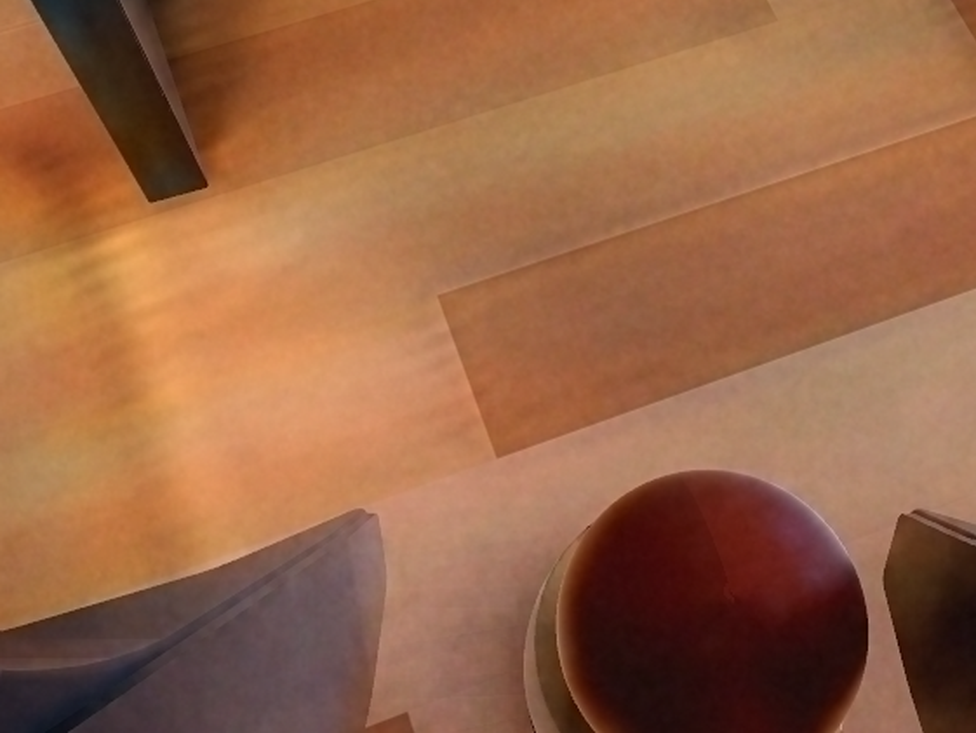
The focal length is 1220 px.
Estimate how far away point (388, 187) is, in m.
0.206
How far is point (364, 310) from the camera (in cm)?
19.7
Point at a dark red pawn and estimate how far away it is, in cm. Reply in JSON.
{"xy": [717, 580], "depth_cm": 10.9}
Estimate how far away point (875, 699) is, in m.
0.174
